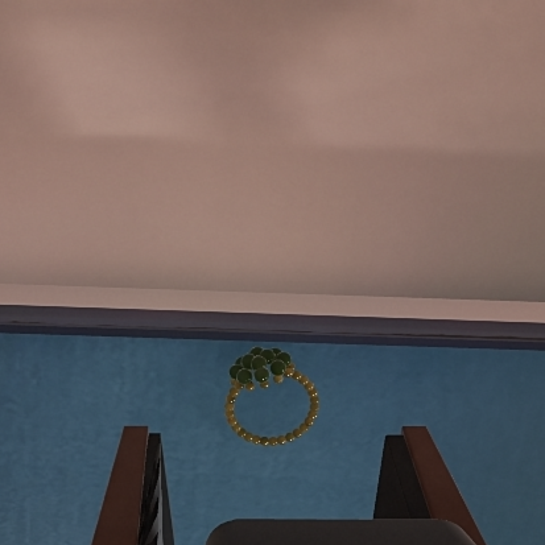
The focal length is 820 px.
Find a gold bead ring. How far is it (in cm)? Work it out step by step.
Pixel: (283, 363)
Edges: (227, 396), (317, 396)
Apparent span = 317 − 227 = 90 px
Real span ≈ 2.0 cm
Depth = focal length × real span ÷ apparent span = 820 × 2.0 ÷ 90 = 18.2 cm
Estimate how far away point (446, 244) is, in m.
0.174
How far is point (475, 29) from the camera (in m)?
0.159
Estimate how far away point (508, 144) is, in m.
0.167
